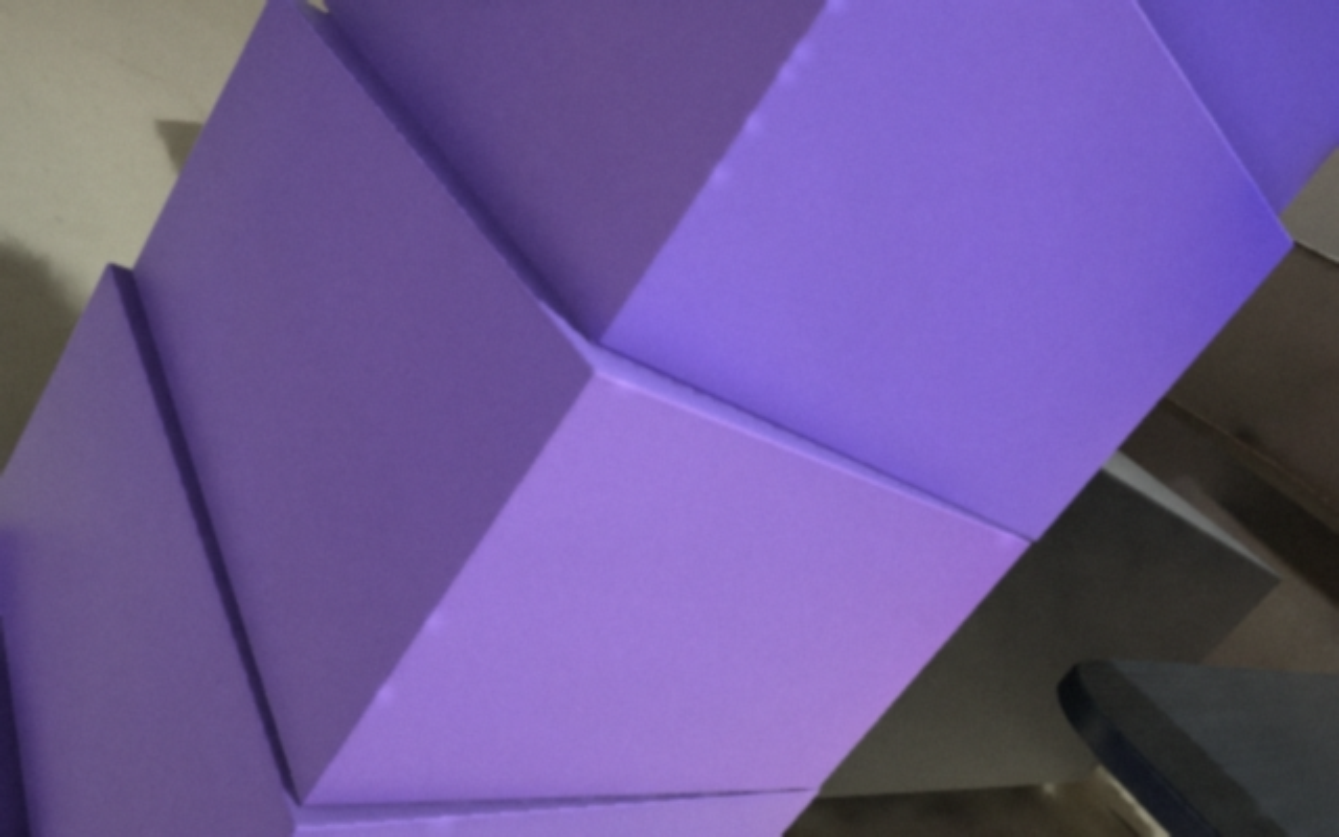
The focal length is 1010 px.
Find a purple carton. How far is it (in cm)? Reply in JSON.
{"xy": [392, 561], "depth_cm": 13.8}
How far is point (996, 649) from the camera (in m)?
0.500
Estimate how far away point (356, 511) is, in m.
0.147
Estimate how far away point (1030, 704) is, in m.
0.581
